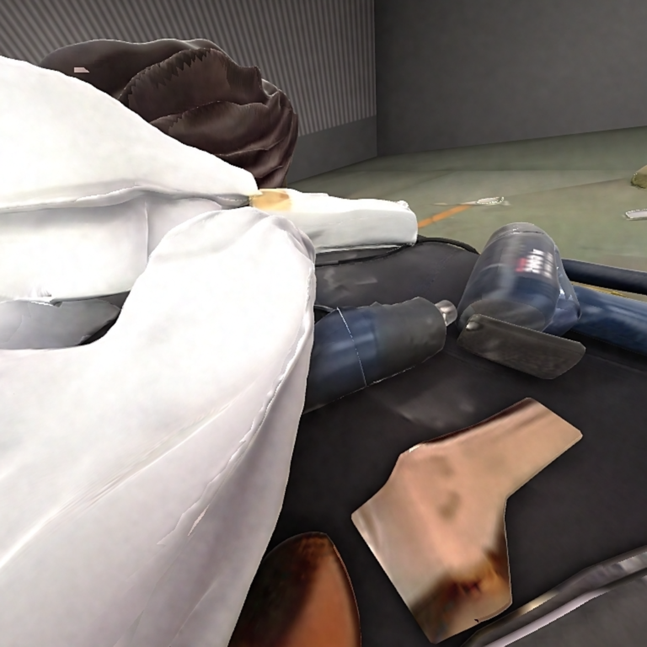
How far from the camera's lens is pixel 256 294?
0.574 feet

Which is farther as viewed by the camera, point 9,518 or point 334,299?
point 334,299

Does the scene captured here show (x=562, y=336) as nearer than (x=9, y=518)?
No

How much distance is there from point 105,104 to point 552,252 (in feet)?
1.98

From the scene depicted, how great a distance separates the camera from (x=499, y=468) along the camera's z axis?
12.0cm

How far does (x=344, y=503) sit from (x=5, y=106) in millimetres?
590

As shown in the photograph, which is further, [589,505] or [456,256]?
[456,256]

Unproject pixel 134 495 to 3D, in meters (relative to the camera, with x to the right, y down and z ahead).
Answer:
(-0.058, 0.053, 0.059)

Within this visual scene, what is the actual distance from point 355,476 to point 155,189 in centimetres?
49.0

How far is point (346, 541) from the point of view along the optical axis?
120 millimetres

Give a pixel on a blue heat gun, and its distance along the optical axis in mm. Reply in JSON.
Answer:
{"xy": [393, 333], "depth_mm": 170}

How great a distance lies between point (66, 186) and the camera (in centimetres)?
27.3

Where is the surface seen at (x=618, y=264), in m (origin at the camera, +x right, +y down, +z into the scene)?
(1.048, -0.208, 0.684)

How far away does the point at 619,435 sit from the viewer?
0.13 meters

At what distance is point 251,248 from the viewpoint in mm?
198

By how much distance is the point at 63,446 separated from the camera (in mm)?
130

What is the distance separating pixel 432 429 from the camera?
0.502 feet

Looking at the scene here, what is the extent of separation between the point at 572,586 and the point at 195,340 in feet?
0.86
